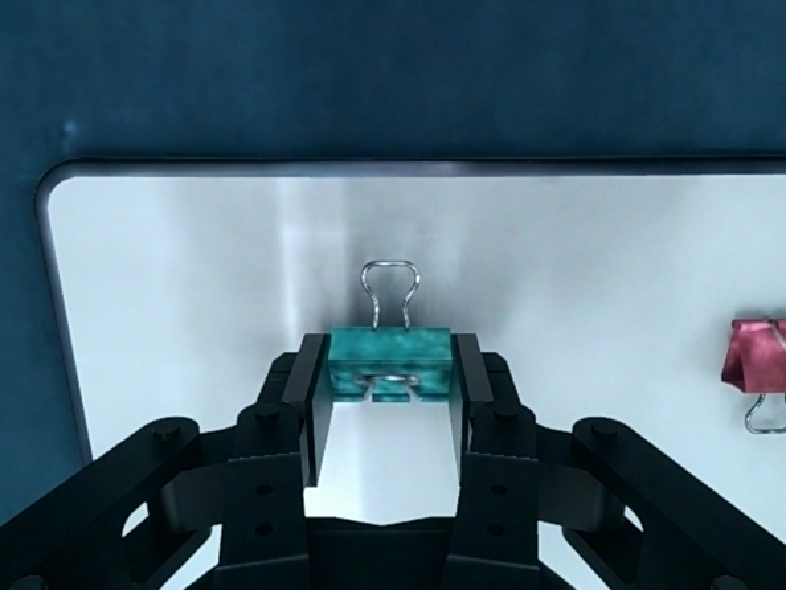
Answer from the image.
The forward offset of the pink binder clip @ column 766, row 365 from the gripper's fingertips along the tool axis is 1.2 centimetres.
Laterally, the pink binder clip @ column 766, row 365 lies away from the gripper tips by 10.4 centimetres right.
